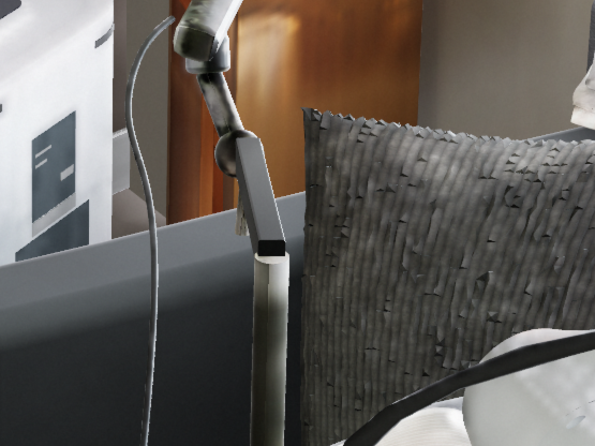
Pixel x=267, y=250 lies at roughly 248cm from the camera.
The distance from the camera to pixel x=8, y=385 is 331cm.
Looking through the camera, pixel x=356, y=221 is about 335cm away.
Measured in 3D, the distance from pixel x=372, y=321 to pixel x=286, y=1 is 77cm.
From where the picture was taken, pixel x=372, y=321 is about 330cm away.
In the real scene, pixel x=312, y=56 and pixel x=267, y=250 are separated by 159cm, point to point.
